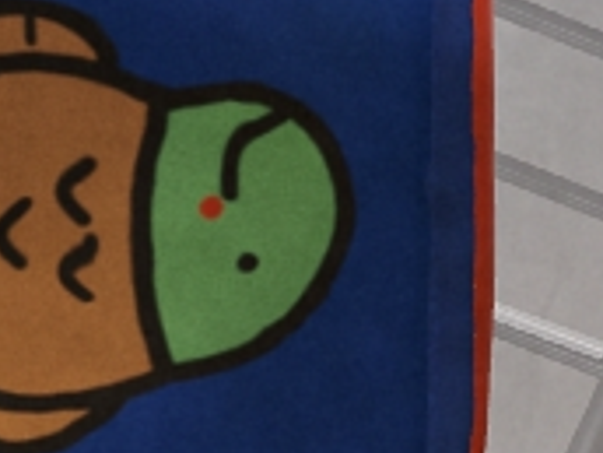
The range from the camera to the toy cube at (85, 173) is 176 mm.
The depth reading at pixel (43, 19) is 174 mm.
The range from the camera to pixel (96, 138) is 176 mm.
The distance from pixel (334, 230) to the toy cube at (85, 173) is 23 mm.
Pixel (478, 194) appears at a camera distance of 186 mm.
